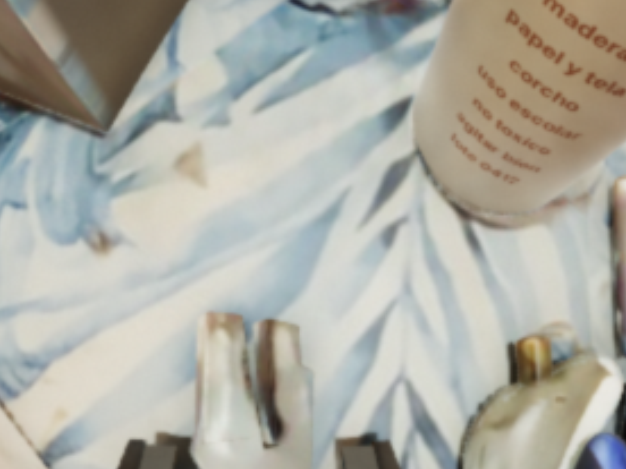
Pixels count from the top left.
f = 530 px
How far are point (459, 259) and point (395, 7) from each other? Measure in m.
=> 0.095 meters.
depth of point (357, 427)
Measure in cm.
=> 14.5 centimeters.
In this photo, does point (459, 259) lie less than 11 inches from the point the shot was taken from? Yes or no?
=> Yes.
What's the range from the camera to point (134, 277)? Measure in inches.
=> 6.1 inches.
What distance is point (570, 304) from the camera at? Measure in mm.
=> 156 millimeters.
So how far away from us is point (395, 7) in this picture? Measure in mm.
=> 182 millimeters.
